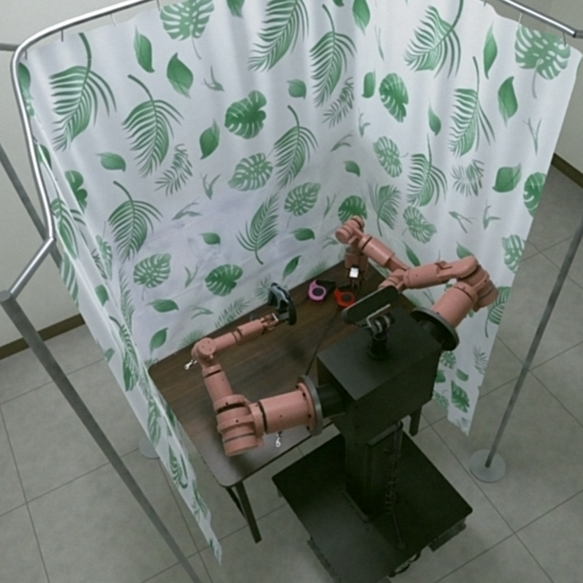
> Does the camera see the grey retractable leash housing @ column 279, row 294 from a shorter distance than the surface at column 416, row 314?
Nope.
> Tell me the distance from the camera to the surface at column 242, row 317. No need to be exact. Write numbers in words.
Two hundred forty-seven centimetres.
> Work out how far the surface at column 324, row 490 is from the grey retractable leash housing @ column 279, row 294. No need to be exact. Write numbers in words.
Eighty-five centimetres.
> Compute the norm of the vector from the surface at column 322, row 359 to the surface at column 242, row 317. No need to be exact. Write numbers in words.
Eighty-six centimetres.
